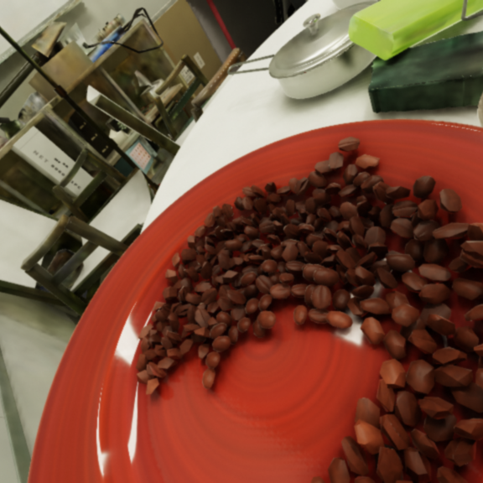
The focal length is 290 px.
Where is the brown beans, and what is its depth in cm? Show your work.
Location: (305, 291)
Edges: (310, 307), (332, 269)
Size in pixels = sqrt((332 - 310)**2 + (307 - 269)**2) = 44 px
True size ~ 2.0 cm
Distance = focal length * true size / size in pixels = 290 * 2.0 / 44 = 13.2 cm
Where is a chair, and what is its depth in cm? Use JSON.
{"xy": [7, 257], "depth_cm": 102.7}
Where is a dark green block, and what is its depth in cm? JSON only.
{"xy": [440, 74], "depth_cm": 16.2}
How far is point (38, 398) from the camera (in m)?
0.612
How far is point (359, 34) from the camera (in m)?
0.204
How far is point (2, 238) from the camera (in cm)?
107.4
